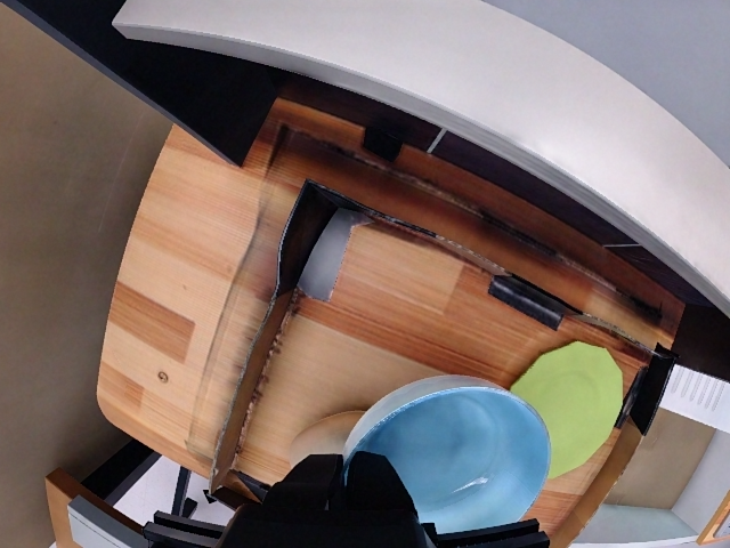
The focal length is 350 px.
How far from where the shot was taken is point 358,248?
0.603ft

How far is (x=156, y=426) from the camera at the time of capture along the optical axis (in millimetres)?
189

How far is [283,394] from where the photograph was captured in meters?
0.188

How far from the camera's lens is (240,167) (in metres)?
0.180

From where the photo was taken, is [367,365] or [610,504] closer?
[367,365]

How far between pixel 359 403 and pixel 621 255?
0.188 m

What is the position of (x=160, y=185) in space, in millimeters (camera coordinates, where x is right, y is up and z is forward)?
(-123, 53, 181)

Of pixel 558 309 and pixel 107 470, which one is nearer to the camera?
pixel 558 309

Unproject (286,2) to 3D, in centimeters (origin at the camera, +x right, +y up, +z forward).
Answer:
(-1.3, 4.5, 4.5)

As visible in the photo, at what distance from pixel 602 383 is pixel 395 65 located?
0.755ft

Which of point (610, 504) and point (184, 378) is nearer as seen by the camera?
point (184, 378)

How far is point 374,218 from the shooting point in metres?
0.183

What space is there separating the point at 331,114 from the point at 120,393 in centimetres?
22.4

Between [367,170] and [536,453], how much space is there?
0.510ft

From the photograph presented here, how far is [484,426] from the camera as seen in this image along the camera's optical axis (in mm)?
121

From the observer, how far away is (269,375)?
0.187m

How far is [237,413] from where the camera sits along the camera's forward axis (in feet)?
0.572
